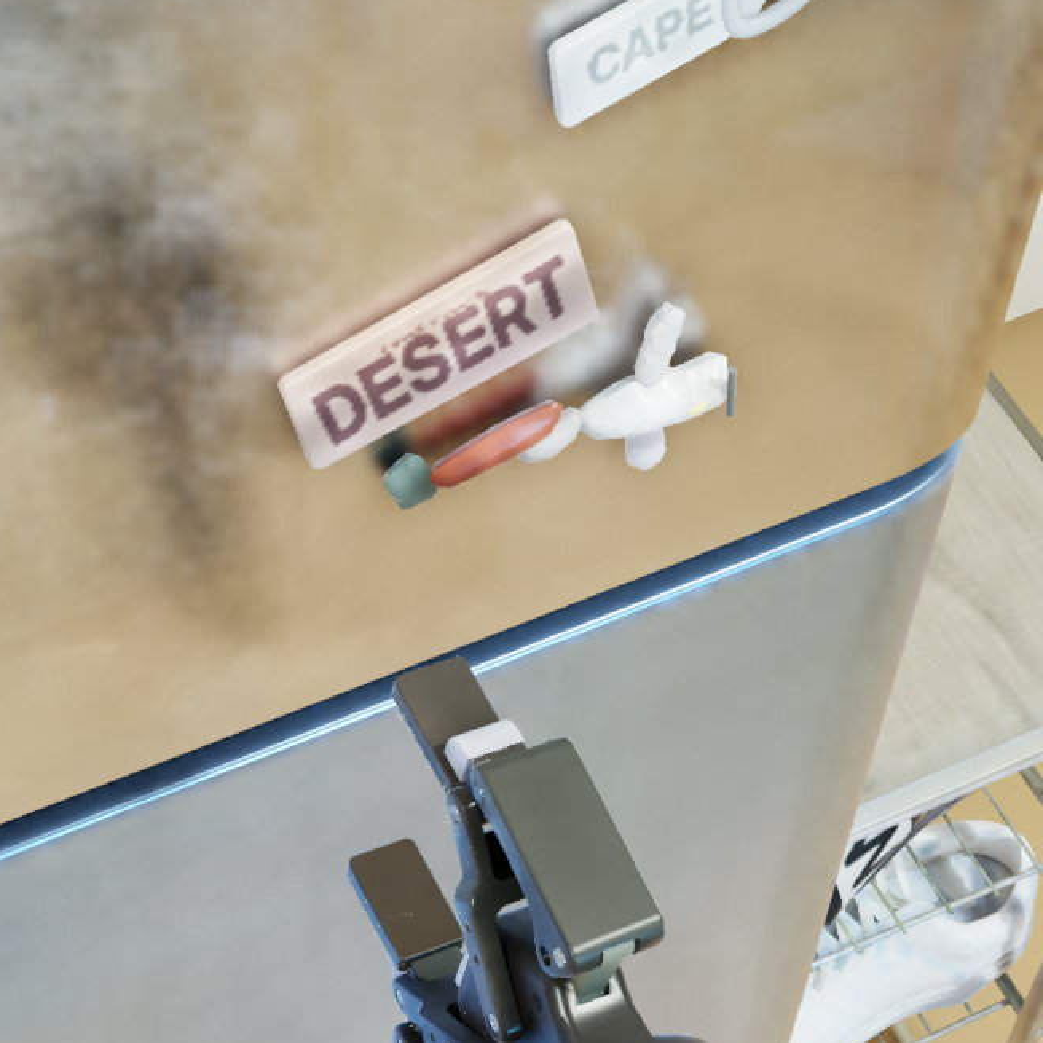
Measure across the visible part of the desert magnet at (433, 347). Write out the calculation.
Real size ≈ 8.6 cm
Edge pixels: (293, 425), (585, 265)
Apparent size = √((585 - 293)² + (425 - 265)²) = 333 px
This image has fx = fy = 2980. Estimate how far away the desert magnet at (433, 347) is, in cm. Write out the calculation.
Depth = focal length · real size / apparent size = 2980 · 8.6 / 333 = 77.0 cm
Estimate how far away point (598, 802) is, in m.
0.75
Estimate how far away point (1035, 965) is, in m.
2.20
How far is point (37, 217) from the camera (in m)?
0.67
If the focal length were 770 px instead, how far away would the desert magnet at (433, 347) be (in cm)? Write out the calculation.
Depth = focal length · real size / apparent size = 770 · 8.6 / 333 = 19.9 cm
